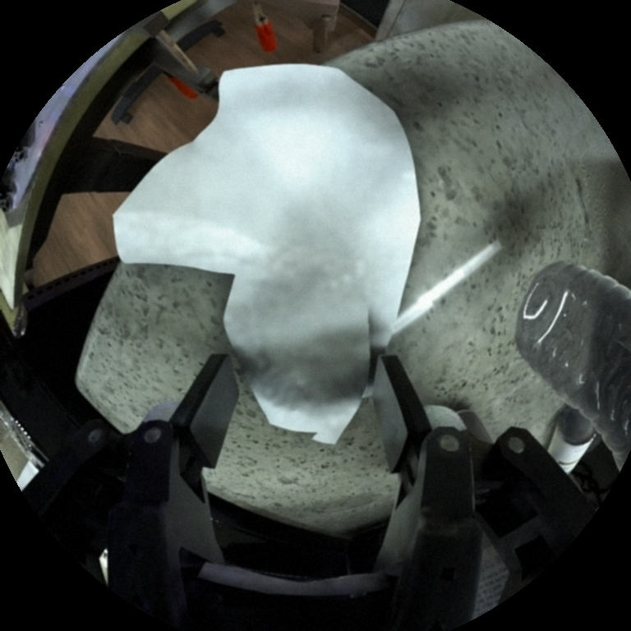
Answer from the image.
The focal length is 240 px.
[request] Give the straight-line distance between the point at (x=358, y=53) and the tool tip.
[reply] 12.8 centimeters away.
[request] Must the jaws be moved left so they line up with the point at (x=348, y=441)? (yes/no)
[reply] no
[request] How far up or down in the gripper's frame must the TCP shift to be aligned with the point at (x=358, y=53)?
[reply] Go 12.7 centimeters up.
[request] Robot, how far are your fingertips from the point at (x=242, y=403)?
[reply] Distance is 4.1 centimeters.
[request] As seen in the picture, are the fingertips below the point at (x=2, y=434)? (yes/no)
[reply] No.
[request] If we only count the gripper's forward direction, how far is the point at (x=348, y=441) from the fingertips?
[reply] 0.7 centimeters forward.
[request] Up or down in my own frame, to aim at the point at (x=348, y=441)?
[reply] Down, in the image.
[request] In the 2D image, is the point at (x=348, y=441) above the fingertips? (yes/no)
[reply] No.
